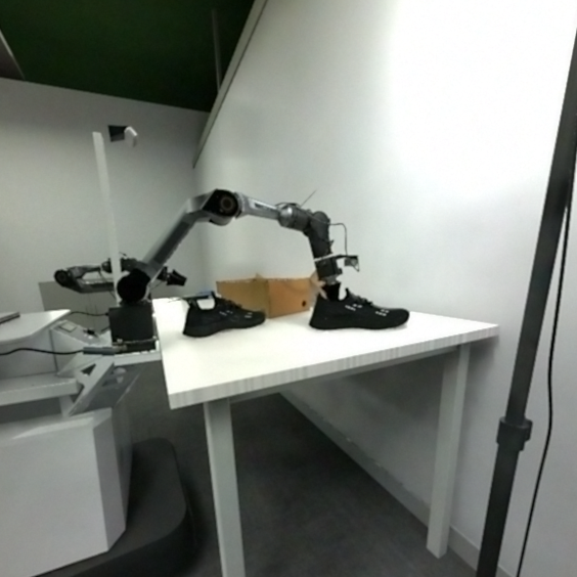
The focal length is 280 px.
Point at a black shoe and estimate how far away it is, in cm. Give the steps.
Pixel: (228, 311)
Edges: (218, 293), (225, 330)
Size in the image = √((225 - 218)² + (330 - 293)²) = 38 px
Actual size ≈ 10.7 cm
Depth = focal length × actual size / size in the image = 280 × 10.7 / 38 = 78.8 cm
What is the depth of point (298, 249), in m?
1.59
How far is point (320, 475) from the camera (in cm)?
125.0
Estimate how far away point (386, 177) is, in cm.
97.0
